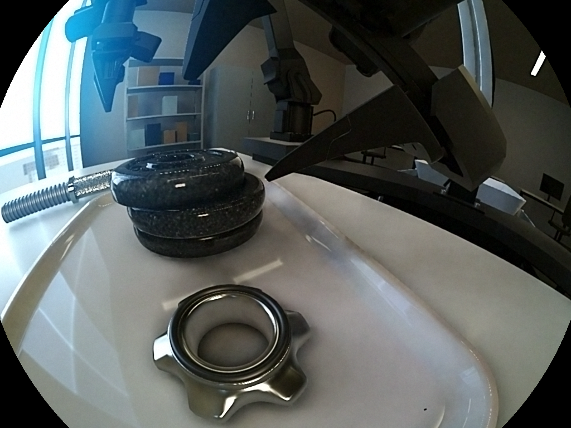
Could you estimate how far the black plate @ (232, 209) is from the camera? Answer: The black plate @ (232, 209) sits about 100 millimetres away.
Going by depth from the camera, is point (450, 284) the nearer one relative to the silver dumbbell bar @ (66, 189)? Answer: Yes.
Depth to the silver collar nut @ (290, 329), please. Answer: Roughly 54 millimetres.
Please compare point (433, 278) and point (356, 37) and say which is nearer to the camera. Answer: It's point (356, 37).
Hey, which is nearer the camera, point (424, 228) or point (337, 284)? Answer: Point (337, 284), it seems.
